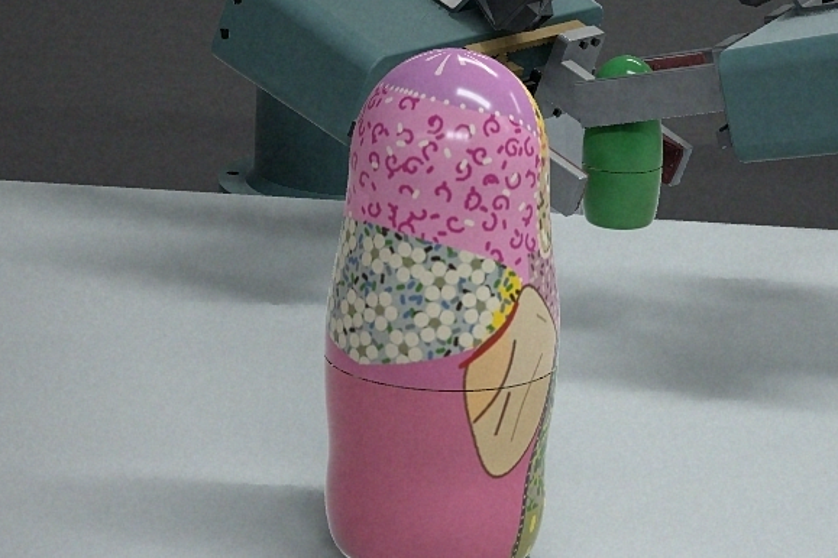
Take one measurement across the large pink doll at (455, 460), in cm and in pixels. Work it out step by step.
Actual size ~ 7.2 cm
Opposite edges: (328, 456), (545, 463)
Size in pixels = sqrt((545 - 328)**2 + (463 - 456)**2) = 217 px
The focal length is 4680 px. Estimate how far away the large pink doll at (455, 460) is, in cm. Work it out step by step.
Distance from the camera = focal length * actual size / size in pixels = 4680 * 7.2 / 217 = 155.3 cm
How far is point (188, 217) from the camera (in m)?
1.975
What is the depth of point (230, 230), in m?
1.959
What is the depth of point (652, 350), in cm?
182.1
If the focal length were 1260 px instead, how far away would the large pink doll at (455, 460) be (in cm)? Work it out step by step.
Distance from the camera = focal length * actual size / size in pixels = 1260 * 7.2 / 217 = 41.8 cm
